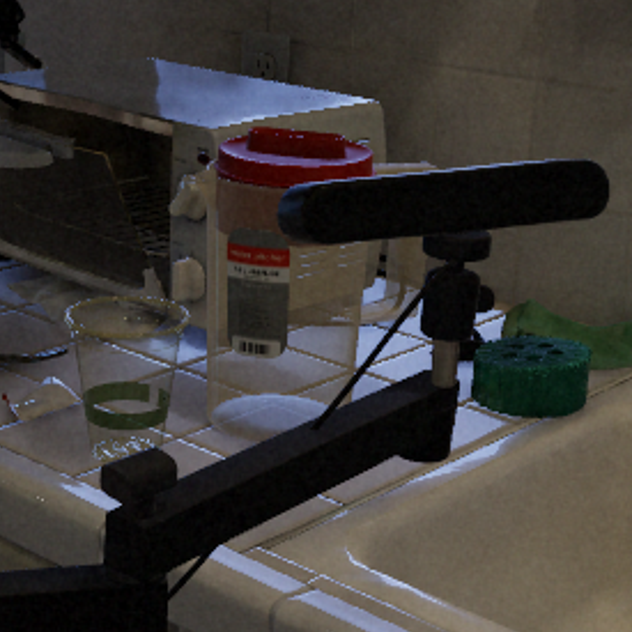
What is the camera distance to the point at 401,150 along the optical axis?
159.3 centimetres

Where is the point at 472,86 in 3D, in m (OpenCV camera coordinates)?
(0.149, -0.221, 1.523)

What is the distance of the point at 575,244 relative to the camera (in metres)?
1.485

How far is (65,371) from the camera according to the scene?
1.322 meters

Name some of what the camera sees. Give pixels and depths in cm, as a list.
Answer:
- clear plastic cup (134,417): 111.8 cm
- green round scrubber (506,380): 127.2 cm

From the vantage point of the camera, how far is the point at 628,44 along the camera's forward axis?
141.1 cm

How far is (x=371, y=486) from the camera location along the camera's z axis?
3.703 feet

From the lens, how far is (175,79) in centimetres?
156.3

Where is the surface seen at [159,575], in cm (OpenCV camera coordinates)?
(-6.4, 10.6, 62.2)

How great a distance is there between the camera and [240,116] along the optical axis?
4.542 feet

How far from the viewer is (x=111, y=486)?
1.988 ft
